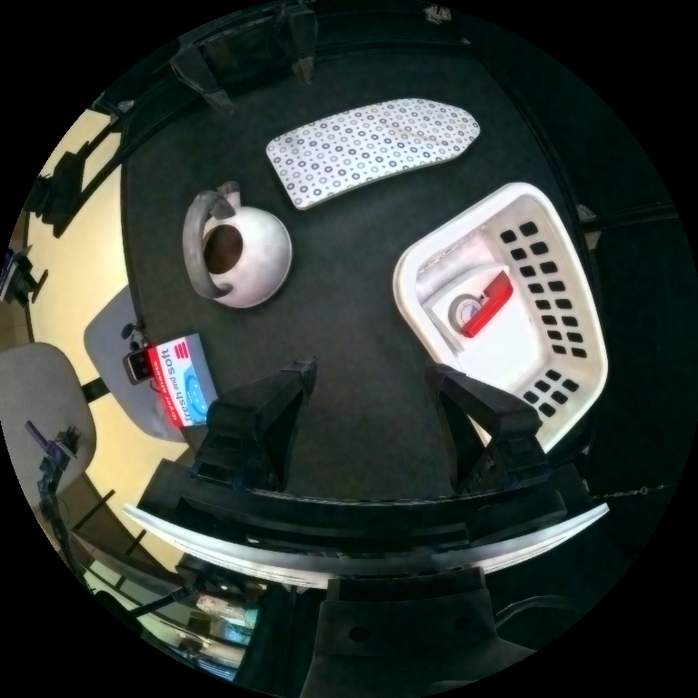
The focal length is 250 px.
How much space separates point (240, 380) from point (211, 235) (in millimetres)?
197

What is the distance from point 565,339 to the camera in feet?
0.77

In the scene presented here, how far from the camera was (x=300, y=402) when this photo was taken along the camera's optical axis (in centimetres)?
12.2

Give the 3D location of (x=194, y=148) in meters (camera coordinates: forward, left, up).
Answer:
(0.237, 0.240, 0.313)

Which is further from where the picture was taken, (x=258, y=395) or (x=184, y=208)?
(x=184, y=208)

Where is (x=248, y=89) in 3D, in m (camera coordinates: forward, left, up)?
(0.214, 0.165, 0.427)

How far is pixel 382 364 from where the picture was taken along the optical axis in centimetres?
30.3

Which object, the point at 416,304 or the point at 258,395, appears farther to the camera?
the point at 416,304

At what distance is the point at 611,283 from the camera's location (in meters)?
0.23

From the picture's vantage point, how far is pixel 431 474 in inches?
13.33

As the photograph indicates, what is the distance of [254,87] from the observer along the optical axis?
214mm

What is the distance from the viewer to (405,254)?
0.17 meters

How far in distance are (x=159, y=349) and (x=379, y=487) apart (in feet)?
1.26

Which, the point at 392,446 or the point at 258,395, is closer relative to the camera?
the point at 258,395

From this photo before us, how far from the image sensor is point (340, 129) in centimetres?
20.9

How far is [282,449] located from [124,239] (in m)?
0.45

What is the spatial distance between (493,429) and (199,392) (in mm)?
321
